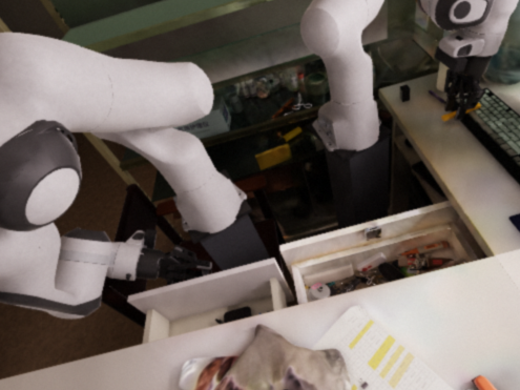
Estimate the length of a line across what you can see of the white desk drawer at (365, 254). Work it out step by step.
Actual size ≈ 44.4 cm
Endpoints: (290, 273), (460, 230)
Apparent size = √((460 − 290)² + (273 − 230)²) = 175 px
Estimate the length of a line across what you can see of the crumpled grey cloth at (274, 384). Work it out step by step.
Actual size ≈ 22.4 cm
Endpoints: (218, 382), (350, 388)
Apparent size = √((350 − 218)² + (388 − 382)²) = 132 px
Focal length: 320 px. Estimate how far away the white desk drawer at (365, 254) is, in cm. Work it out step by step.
Distance from the camera = focal length × actual size ÷ apparent size = 320 × 44.4 ÷ 175 = 81.2 cm
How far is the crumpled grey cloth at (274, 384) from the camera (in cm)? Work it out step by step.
Distance from the camera = focal length × actual size ÷ apparent size = 320 × 22.4 ÷ 132 = 54.3 cm
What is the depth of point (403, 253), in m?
0.845
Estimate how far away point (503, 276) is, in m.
0.597
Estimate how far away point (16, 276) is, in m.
0.431
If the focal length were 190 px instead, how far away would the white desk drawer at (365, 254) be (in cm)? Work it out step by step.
Distance from the camera = focal length × actual size ÷ apparent size = 190 × 44.4 ÷ 175 = 48.2 cm
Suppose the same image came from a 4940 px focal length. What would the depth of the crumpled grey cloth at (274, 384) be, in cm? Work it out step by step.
Distance from the camera = focal length × actual size ÷ apparent size = 4940 × 22.4 ÷ 132 = 838.3 cm
